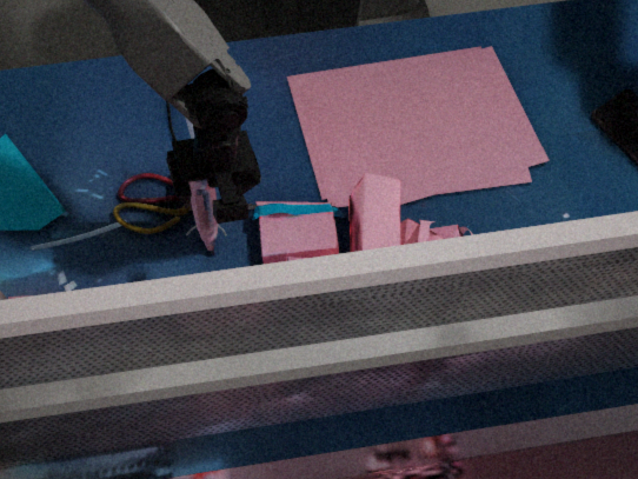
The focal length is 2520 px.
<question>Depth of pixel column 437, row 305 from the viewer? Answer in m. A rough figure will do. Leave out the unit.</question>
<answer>3.1</answer>
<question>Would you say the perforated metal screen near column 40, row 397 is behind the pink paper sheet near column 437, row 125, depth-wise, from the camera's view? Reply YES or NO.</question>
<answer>NO.</answer>
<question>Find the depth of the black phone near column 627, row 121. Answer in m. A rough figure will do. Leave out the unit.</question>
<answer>3.7</answer>
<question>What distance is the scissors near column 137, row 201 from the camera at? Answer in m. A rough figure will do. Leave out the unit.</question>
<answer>3.5</answer>
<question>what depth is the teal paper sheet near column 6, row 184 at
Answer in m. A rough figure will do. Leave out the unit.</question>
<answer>3.5</answer>
